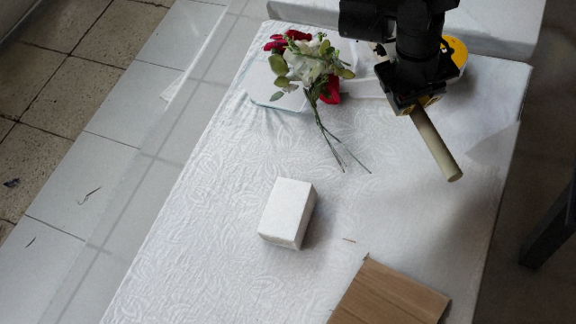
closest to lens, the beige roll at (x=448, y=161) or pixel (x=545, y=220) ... beige roll at (x=448, y=161)
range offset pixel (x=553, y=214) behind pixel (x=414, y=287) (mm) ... 173
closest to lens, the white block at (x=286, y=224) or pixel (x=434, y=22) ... pixel (x=434, y=22)
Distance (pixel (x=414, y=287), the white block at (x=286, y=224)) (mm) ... 202
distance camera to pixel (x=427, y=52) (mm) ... 579
